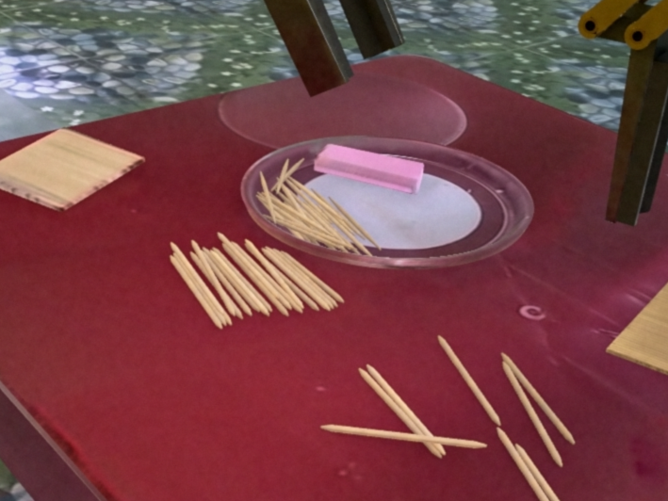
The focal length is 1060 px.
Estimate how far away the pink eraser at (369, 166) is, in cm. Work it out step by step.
Real span ≈ 6.0 cm
Endpoints: (316, 154), (421, 179)
Apparent span = √((421 - 316)² + (179 - 154)²) = 108 px
Distance = focal length × real span / apparent span = 1060 × 6.0 / 108 = 58.9 cm
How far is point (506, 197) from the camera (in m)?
0.560
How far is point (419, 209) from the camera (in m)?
0.546
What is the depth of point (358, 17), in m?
0.563
